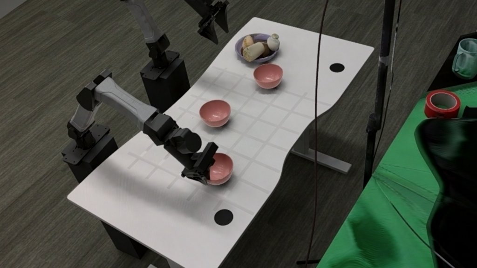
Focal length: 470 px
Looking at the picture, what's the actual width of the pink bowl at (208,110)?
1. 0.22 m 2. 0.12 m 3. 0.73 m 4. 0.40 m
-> 2. 0.12 m
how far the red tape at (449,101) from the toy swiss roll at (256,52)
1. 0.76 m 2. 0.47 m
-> 1. 0.76 m
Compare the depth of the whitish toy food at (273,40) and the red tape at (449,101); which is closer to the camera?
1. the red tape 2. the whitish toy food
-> 1. the red tape
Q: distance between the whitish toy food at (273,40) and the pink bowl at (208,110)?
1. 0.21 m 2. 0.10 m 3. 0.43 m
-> 3. 0.43 m
